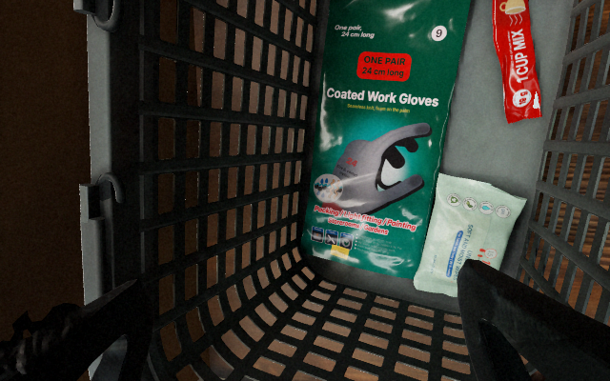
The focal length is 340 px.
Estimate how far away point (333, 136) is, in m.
0.366
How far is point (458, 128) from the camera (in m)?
0.340
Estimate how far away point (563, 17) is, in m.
0.291
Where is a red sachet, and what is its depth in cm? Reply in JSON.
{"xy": [517, 26], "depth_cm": 30.4}
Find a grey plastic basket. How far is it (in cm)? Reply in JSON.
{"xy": [111, 233], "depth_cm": 19.5}
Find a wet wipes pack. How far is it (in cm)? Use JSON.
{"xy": [460, 214], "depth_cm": 32.7}
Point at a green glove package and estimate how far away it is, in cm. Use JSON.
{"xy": [384, 54], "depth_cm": 34.8}
